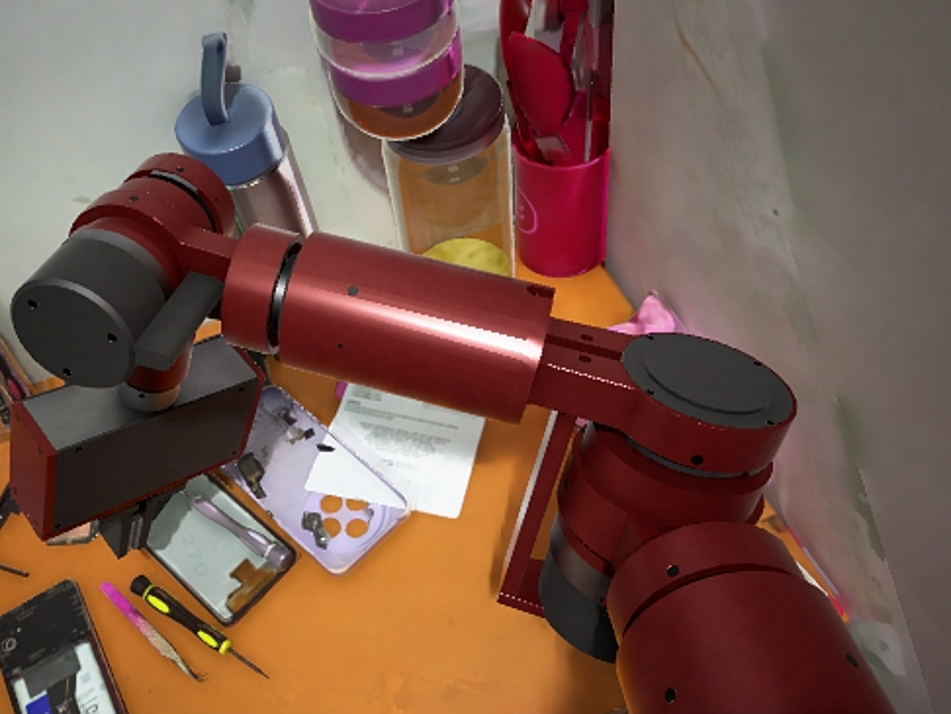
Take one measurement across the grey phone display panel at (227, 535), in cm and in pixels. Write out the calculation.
True span ≈ 8.2 cm
Opposite edges: (181, 584), (254, 509)
Span in the image = √((254 - 181)² + (584 - 509)²) = 105 px
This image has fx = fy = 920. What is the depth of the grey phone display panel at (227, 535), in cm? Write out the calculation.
Depth = focal length × true span / span in the image = 920 × 8.2 / 105 = 71.8 cm
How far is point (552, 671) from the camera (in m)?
0.65
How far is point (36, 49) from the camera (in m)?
0.60
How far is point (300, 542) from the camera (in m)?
0.71
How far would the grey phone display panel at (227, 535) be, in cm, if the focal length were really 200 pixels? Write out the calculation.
Depth = focal length × true span / span in the image = 200 × 8.2 / 105 = 15.6 cm
